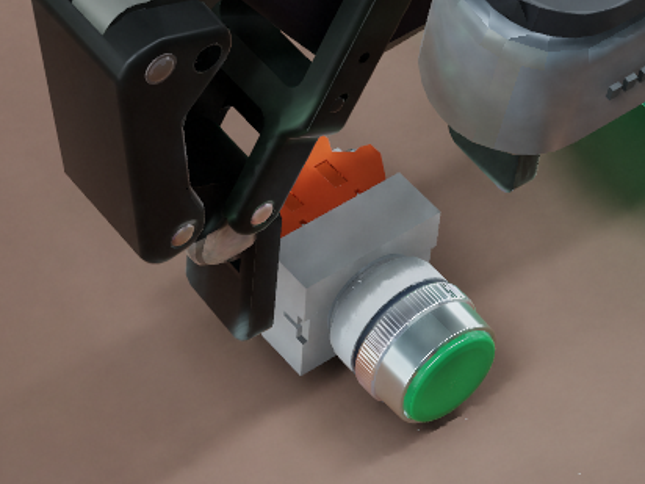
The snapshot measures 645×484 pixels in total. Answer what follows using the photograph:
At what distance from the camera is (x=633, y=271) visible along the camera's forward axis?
553 millimetres

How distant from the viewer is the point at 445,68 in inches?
13.02

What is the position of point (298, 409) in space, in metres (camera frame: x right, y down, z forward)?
(-0.005, 0.036, 0.524)

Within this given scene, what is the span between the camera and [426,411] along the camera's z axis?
0.51m

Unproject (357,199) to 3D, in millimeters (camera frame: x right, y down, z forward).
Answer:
(7, -9, 524)

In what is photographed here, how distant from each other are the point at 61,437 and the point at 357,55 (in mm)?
128

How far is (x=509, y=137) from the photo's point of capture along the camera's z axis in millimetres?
334

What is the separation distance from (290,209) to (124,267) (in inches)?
1.84

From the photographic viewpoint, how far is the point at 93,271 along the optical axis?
1.792 feet

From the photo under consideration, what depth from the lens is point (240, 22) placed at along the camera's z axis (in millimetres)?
449

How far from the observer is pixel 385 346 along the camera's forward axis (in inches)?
19.89

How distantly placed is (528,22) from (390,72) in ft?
0.90

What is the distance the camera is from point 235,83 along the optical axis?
0.46 m

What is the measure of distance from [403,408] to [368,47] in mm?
104

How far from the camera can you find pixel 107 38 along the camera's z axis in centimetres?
40.0

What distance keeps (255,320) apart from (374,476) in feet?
0.17

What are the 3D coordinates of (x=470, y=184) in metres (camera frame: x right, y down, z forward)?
(0.034, -0.013, 0.568)
